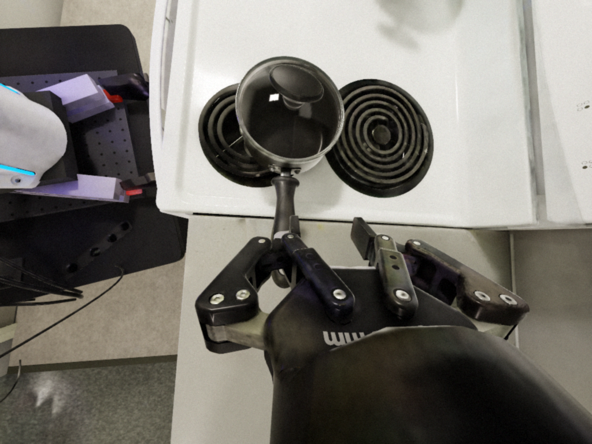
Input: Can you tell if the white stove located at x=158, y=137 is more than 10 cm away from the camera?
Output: yes
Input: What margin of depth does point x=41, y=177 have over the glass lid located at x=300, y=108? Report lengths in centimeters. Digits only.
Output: 10.3
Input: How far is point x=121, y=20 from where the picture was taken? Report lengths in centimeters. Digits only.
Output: 117.6
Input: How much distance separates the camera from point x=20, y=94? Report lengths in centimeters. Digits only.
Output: 34.3
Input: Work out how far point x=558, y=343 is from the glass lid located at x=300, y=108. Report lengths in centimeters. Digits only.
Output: 56.9
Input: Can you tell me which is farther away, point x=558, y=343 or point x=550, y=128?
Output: point x=558, y=343
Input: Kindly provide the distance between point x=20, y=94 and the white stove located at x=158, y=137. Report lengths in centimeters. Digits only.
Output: 25.4
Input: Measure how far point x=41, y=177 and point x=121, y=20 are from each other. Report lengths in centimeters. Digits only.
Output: 156.8
